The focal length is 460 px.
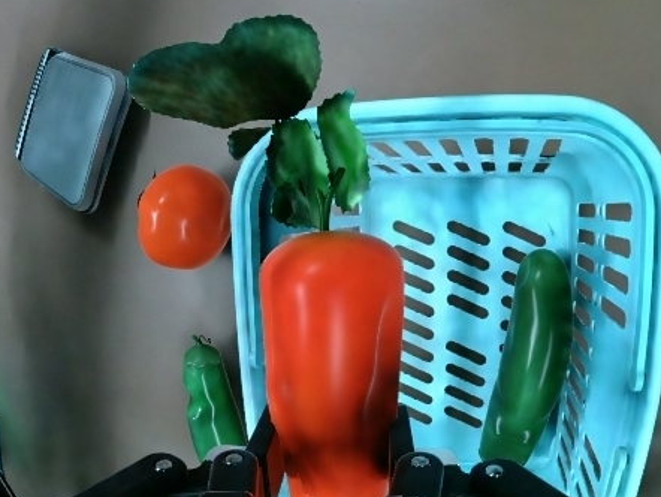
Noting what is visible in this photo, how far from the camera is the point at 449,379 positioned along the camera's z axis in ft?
1.10

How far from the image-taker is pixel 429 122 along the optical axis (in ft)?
0.59

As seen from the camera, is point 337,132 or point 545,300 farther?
point 545,300

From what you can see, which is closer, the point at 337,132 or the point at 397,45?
the point at 337,132

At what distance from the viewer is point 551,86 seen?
291 mm

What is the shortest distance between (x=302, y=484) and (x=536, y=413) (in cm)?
20.5

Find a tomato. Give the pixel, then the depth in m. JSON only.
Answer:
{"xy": [184, 222], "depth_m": 0.316}

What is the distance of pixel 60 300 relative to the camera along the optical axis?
50.1 centimetres

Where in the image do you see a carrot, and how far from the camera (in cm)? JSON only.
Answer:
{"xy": [358, 352], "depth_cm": 11.6}

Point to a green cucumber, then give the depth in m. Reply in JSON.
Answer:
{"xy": [527, 377], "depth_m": 0.269}

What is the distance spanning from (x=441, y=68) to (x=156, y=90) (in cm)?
26.2

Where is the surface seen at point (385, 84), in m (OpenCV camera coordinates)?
(0.040, -0.126, 0.336)

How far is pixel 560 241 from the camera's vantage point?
0.972 ft

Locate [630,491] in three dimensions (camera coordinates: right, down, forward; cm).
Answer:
(13.4, 10.8, 15.4)

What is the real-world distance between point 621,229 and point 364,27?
252 millimetres

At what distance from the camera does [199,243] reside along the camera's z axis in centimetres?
32.5

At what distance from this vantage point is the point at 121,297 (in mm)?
456

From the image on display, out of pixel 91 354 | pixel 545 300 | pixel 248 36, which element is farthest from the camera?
pixel 91 354

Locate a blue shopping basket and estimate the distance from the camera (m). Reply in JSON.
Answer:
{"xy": [628, 162], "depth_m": 0.155}

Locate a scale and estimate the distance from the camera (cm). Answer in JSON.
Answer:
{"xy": [82, 110], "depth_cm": 40.6}

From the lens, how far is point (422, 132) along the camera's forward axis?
187 millimetres

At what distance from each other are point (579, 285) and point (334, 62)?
0.25m
